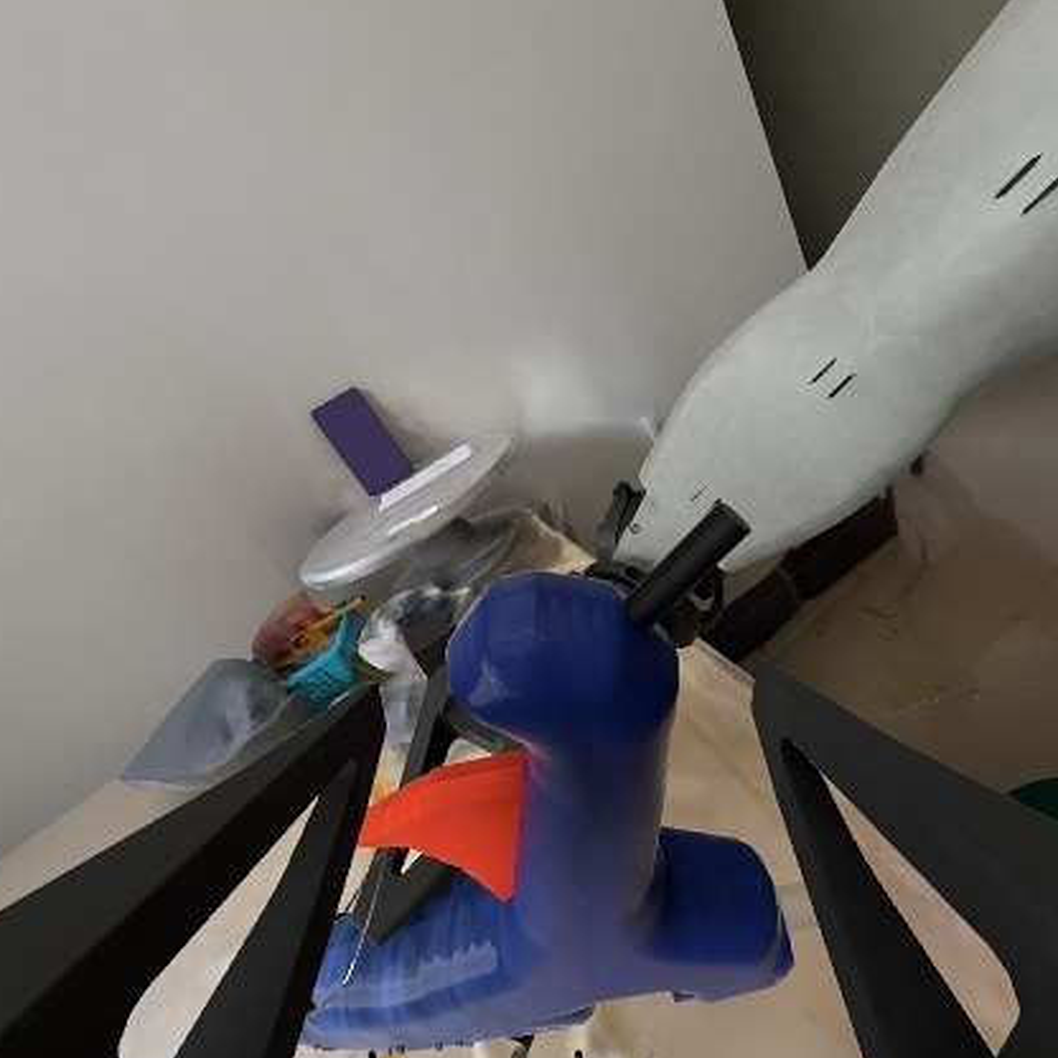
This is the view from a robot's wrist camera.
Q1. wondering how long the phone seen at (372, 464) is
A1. About 6.7 inches.

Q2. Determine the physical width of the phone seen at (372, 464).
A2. About 3.3 inches.

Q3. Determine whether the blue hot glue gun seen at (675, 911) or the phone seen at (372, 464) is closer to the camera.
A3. The blue hot glue gun.

